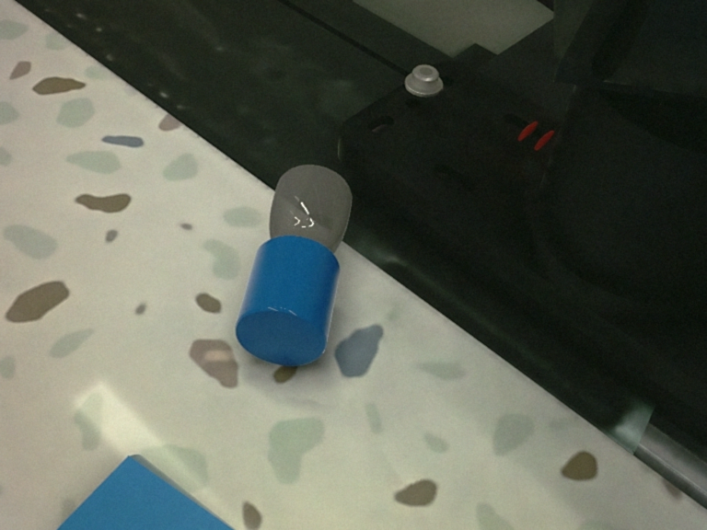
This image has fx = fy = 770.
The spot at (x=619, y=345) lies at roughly 22 centimetres from the camera.
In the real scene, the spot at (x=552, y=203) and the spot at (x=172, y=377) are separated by 12 centimetres, point to point.
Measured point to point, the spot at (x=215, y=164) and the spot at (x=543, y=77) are 13 centimetres apart.
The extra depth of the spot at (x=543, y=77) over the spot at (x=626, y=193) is 11 centimetres.
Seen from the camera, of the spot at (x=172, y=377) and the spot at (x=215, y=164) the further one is the spot at (x=215, y=164).
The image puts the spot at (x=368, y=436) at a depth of 22 centimetres.
